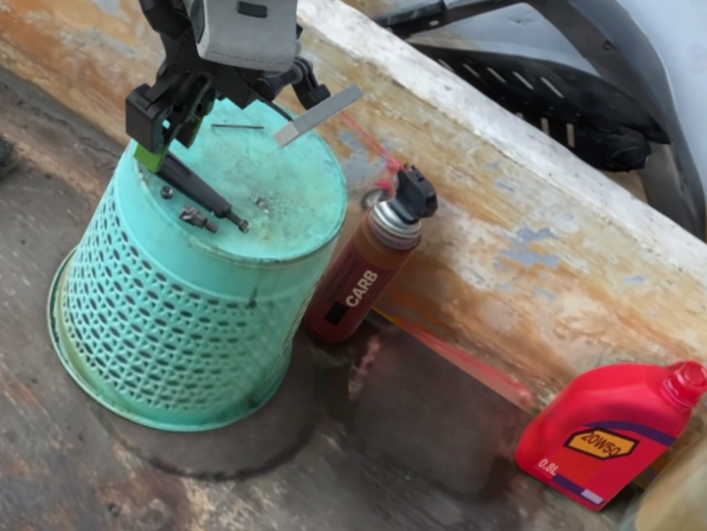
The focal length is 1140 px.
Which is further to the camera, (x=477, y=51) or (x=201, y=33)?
(x=477, y=51)

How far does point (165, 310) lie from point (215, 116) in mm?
178

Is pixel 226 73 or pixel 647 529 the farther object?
pixel 647 529

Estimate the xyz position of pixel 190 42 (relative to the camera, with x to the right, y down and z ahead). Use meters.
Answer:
(-0.115, -0.157, 0.811)

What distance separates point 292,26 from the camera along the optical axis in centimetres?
76.9

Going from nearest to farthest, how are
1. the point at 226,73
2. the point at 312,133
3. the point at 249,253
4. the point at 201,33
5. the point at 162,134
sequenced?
the point at 201,33, the point at 226,73, the point at 162,134, the point at 249,253, the point at 312,133

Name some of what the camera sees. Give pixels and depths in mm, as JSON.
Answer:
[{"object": "red oil bottle", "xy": [580, 424], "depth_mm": 1163}, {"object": "red spray can", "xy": [332, 306], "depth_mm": 1192}, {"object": "dark screwdriver", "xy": [183, 179], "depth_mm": 942}]

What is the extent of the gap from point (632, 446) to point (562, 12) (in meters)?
0.436

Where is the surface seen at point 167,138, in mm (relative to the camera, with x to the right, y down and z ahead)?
(-144, -98, 888)

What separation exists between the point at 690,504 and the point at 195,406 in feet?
1.592

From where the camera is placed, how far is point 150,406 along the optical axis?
108.2 centimetres

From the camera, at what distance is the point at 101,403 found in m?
1.088

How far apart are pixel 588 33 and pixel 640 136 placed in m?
0.115

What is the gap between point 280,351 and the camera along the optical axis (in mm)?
1102

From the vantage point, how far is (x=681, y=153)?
3.853 ft

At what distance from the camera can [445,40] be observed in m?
1.140

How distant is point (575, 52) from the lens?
43.97 inches

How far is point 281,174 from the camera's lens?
1009 mm
